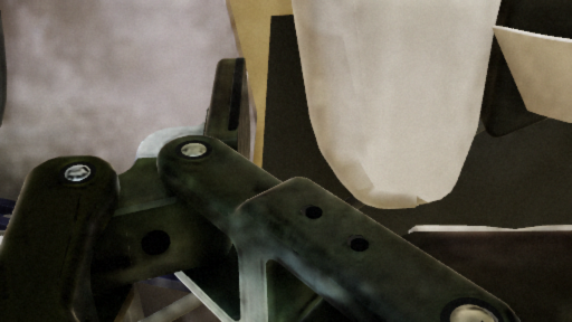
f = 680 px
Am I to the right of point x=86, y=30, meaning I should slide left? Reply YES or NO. YES.
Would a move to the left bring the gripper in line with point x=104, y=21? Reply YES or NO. YES.
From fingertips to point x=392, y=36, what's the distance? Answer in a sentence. It measures 5.5cm.
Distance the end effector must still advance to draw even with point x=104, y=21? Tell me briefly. About 12.7cm along the axis.
